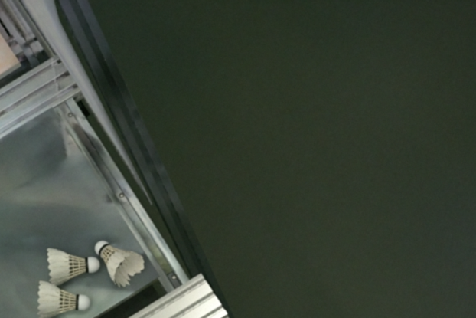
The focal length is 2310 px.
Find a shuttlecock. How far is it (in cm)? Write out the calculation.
Pixel: (61, 265)
Edges: (48, 267), (99, 263)
Apparent span = √((99 - 48)² + (267 - 263)²) = 51 px
Real span ≈ 8.9 cm
Distance = focal length × real span / apparent span = 2310 × 8.9 / 51 = 403.1 cm
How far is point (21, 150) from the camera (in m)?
4.06
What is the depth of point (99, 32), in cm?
356.0
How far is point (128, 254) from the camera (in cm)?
390.6
